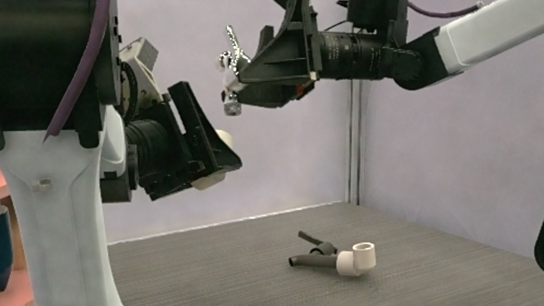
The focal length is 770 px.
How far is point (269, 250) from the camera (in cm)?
133.8
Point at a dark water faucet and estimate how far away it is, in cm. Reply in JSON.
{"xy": [320, 256], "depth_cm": 122.8}
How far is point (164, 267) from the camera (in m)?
1.26
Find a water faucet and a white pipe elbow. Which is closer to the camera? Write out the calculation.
Water faucet: at (228, 61), depth ≈ 91.2 cm
White pipe elbow: at (349, 267), depth ≈ 118.6 cm
Depths: 91.2 < 118.6
Closer: water faucet
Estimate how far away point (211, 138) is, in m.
0.85
